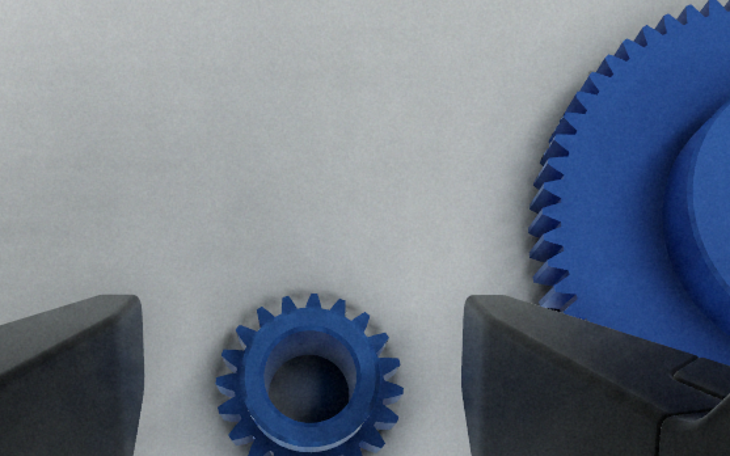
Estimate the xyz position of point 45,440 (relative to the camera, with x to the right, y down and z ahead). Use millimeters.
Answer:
(-24, 16, 87)

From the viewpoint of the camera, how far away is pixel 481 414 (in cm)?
10.8

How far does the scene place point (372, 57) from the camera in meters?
0.16

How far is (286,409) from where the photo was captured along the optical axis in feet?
0.49

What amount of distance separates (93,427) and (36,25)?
0.08 m

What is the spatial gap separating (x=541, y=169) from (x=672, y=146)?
16mm

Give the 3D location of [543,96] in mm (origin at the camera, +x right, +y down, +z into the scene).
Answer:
(24, -18, 161)

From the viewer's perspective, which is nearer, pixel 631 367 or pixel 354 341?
pixel 631 367

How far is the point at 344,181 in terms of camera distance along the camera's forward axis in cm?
15.7

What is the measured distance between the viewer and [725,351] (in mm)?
144

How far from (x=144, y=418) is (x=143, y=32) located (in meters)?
0.05

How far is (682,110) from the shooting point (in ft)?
0.49

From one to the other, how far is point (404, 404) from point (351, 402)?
2.2 cm

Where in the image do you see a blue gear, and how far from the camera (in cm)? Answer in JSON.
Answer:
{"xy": [344, 338], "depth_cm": 13.1}

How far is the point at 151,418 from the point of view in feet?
0.48

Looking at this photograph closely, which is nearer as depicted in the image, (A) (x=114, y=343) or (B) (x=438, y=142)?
(A) (x=114, y=343)

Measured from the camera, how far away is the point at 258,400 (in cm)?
12.9

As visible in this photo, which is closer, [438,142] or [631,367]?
[631,367]
